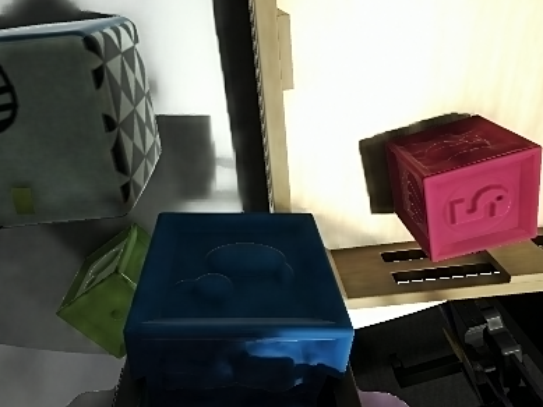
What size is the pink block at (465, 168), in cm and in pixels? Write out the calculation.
Actual size ≈ 7.4 cm
Edge pixels: (454, 121), (485, 249)
Size in pixels = √((485 - 454)² + (249 - 121)²) = 132 px
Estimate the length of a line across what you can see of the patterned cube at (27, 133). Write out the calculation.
Actual size ≈ 7.9 cm
Edge pixels: (6, 29), (47, 224)
Size in pixels = √((47 - 6)² + (224 - 29)²) = 199 px
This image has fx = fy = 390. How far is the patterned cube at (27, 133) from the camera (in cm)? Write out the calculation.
Distance = focal length · actual size / size in pixels = 390 · 7.9 / 199 = 15.5 cm
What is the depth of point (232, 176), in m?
0.25
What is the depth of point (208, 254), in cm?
11.8
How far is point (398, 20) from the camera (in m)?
0.20
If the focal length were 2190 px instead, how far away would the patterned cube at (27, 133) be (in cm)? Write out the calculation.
Distance = focal length · actual size / size in pixels = 2190 · 7.9 / 199 = 86.9 cm
